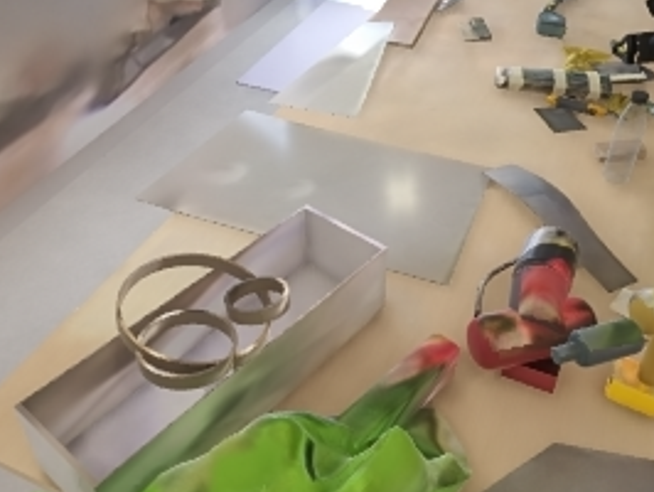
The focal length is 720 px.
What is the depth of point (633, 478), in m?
0.97
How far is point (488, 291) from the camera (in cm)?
124.5
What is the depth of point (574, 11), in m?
2.18
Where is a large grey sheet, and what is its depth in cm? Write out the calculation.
Position in the image: (259, 185)
Edge pixels: (194, 152), (471, 227)
Size in pixels = √((471 − 194)² + (227 − 152)²) = 287 px
True size ≈ 61.9 cm
Depth = focal length × true size ÷ size in pixels = 720 × 61.9 ÷ 287 = 155.3 cm
